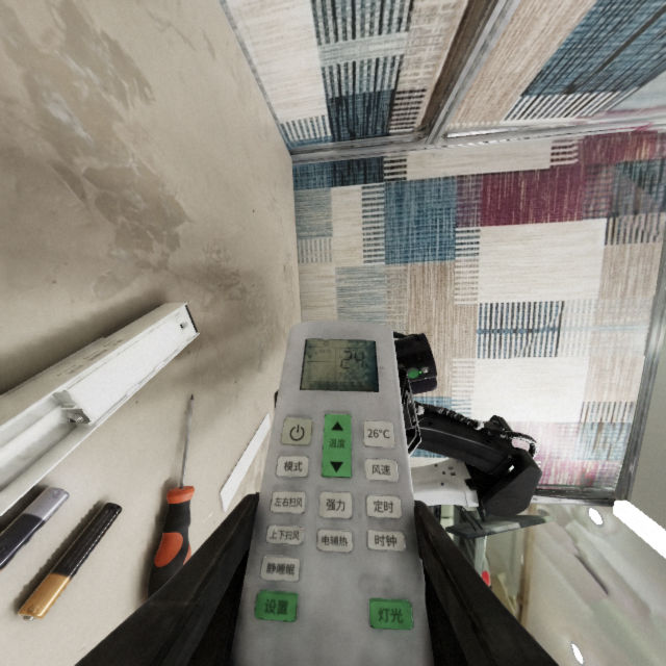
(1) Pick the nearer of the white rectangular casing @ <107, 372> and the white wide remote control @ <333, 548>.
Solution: the white wide remote control
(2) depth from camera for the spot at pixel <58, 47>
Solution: about 125 mm
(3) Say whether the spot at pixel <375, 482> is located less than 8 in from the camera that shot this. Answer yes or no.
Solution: yes
